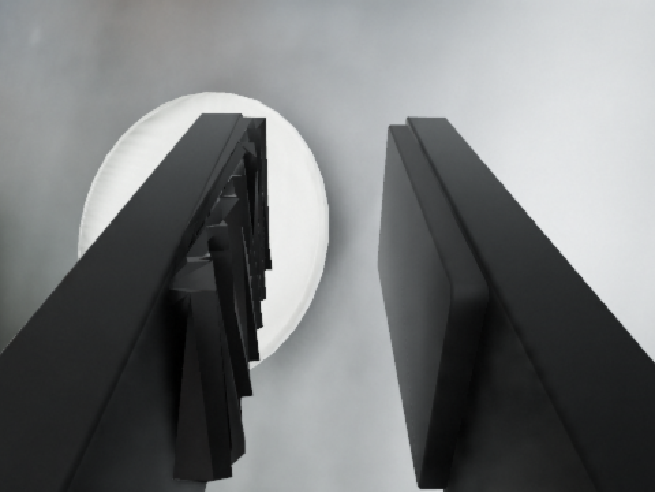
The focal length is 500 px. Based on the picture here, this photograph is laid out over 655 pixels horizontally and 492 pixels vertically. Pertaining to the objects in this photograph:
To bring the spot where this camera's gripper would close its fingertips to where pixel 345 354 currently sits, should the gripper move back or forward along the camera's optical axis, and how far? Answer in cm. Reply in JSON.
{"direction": "forward", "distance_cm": 5.3}

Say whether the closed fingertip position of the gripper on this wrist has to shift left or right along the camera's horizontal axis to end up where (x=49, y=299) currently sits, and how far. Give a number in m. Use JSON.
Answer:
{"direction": "left", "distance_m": 0.020}

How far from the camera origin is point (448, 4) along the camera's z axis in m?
0.140

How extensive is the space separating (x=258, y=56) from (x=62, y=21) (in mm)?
94

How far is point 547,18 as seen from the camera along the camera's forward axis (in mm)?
129

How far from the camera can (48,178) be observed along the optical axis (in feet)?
0.626

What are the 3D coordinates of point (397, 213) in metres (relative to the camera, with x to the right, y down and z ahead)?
(0.010, -0.004, 0.069)

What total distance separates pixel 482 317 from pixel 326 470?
0.111m

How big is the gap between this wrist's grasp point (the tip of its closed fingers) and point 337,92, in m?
0.074

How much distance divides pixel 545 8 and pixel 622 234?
6.2cm

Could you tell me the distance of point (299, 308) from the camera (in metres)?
0.112

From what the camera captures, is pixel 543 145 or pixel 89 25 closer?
pixel 543 145

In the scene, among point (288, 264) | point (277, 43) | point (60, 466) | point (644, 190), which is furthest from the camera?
point (277, 43)

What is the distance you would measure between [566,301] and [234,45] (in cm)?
15.5

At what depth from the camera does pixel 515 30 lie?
0.132 metres

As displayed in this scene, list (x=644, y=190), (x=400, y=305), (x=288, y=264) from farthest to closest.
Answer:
1. (x=288, y=264)
2. (x=644, y=190)
3. (x=400, y=305)

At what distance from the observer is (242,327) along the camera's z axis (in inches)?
2.38

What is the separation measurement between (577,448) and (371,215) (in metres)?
0.116

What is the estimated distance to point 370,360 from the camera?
0.446 ft

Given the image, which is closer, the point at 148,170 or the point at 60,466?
the point at 60,466

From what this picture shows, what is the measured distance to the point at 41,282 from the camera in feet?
0.609

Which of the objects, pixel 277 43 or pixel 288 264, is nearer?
pixel 288 264

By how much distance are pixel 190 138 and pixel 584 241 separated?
9.7 cm

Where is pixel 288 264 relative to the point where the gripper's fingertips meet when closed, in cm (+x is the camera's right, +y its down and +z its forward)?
(-1.0, 1.3, 5.3)

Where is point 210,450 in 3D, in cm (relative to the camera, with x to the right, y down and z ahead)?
(-1.2, 2.1, 5.1)

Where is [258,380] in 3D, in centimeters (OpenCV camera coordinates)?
(-2.0, 4.0, 14.8)

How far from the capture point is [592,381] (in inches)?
1.20
